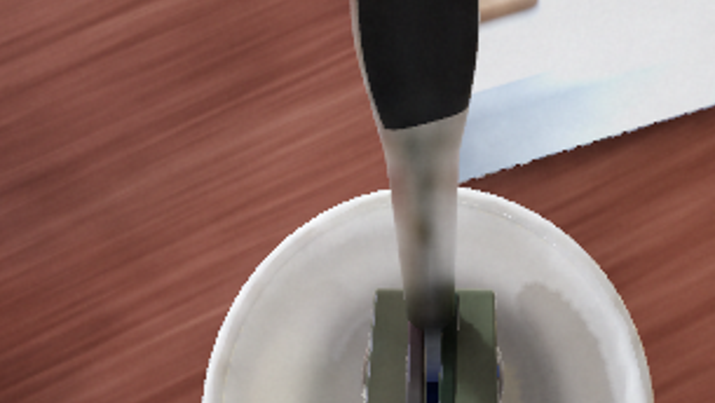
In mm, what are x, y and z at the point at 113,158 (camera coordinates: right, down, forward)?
(-77, -14, 282)

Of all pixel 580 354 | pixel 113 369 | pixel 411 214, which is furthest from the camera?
pixel 113 369

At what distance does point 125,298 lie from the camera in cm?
27.1

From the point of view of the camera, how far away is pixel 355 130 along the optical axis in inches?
10.86

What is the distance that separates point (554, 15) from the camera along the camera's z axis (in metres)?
0.27

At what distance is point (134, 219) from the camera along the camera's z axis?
27.6 centimetres

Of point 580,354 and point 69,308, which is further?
point 69,308

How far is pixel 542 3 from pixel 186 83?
121 millimetres

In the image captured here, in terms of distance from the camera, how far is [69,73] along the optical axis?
29.0cm

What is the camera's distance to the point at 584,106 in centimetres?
26.6

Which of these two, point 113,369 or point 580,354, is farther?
point 113,369

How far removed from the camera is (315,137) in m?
0.28

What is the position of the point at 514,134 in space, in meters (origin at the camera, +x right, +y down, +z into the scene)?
(0.050, -0.021, 0.266)

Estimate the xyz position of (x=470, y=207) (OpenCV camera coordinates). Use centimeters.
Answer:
(2.2, 0.1, 16.6)

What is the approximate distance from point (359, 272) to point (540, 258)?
0.06 meters

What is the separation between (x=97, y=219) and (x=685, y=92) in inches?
7.52

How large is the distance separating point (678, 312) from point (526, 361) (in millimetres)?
51

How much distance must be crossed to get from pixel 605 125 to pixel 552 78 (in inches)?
0.91

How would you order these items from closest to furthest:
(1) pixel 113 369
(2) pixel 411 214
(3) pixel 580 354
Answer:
1. (2) pixel 411 214
2. (3) pixel 580 354
3. (1) pixel 113 369

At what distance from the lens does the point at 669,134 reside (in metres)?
0.27

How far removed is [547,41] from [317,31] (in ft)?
0.25

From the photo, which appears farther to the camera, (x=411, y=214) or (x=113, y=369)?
(x=113, y=369)

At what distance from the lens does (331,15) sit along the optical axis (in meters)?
0.29
